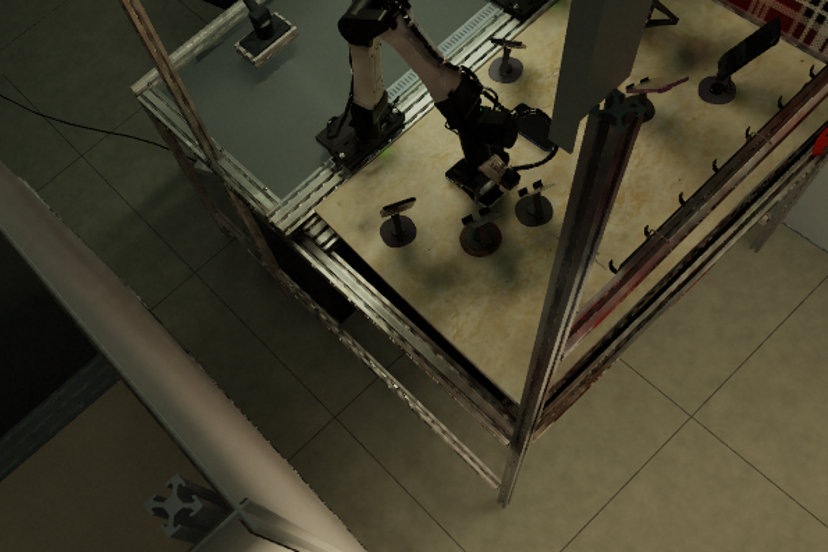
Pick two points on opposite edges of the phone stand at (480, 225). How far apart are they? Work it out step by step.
Physical size ≈ 10.6 cm
Edges: (479, 257), (482, 208)
Size in pixels = √((482 - 479)² + (257 - 208)²) = 49 px
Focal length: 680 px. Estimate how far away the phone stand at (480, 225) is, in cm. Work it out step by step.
Depth = focal length · physical size / size in pixels = 680 · 10.6 / 49 = 147.1 cm
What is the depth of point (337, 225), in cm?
162.8
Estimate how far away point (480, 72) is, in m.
1.73
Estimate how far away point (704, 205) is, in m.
1.02
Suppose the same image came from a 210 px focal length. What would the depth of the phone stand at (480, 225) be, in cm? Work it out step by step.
Depth = focal length · physical size / size in pixels = 210 · 10.6 / 49 = 45.4 cm
